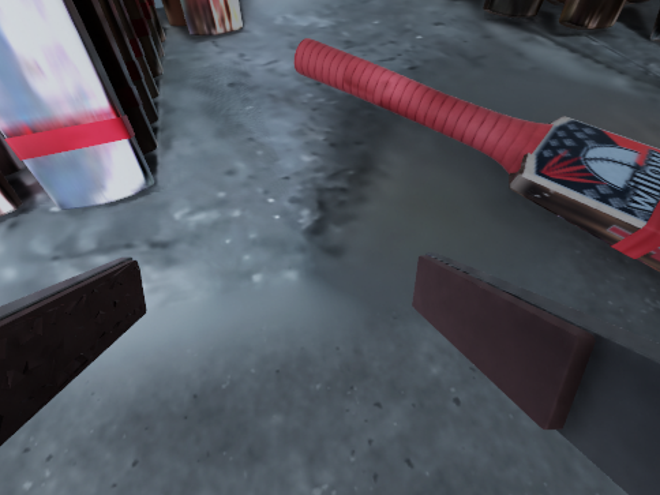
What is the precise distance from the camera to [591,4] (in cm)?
56.5

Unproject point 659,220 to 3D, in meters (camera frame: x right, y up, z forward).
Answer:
(0.247, 0.015, 0.253)

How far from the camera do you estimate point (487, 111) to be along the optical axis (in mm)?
321

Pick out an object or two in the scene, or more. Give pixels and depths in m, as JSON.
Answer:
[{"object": "leaning bat", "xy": [34, 79], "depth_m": 0.223}, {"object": "cricket bat", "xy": [657, 187], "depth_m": 0.275}]

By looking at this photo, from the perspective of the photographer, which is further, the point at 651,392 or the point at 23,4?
the point at 23,4

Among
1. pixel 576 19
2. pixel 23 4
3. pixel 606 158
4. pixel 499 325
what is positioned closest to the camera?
pixel 499 325

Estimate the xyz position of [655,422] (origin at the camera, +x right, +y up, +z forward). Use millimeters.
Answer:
(42, -24, 40)

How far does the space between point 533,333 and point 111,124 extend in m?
0.357

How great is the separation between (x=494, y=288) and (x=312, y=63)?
400 millimetres

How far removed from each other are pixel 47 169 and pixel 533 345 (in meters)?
0.393

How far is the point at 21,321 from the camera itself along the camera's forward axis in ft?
0.136

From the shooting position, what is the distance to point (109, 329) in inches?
2.57

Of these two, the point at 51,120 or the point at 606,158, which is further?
the point at 606,158

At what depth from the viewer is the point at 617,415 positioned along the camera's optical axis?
44mm

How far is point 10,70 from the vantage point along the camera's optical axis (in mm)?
214

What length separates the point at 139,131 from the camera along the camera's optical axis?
0.319 metres

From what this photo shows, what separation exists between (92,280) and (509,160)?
34.7cm

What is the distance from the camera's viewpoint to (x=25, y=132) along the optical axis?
0.232 metres
